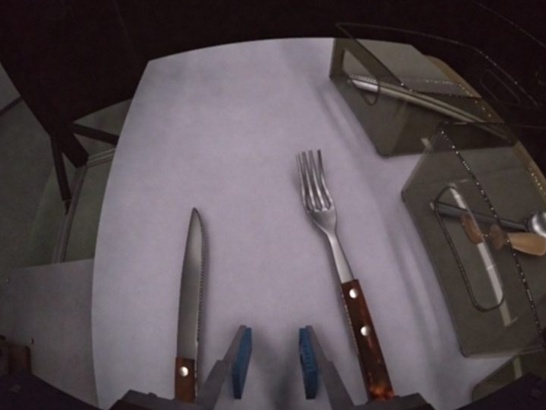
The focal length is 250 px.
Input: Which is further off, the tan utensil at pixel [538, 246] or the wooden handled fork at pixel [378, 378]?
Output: The tan utensil, it's more distant.
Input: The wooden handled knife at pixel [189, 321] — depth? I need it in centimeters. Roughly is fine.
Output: It's about 14cm away.
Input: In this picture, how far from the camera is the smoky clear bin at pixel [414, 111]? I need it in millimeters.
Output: Close to 165mm.
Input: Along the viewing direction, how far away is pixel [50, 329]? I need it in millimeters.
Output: 309mm.
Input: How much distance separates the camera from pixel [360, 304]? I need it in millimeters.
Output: The camera is 142mm from pixel [360, 304].
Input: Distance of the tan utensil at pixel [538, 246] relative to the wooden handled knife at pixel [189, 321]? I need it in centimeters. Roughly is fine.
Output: Somewhere around 31cm.
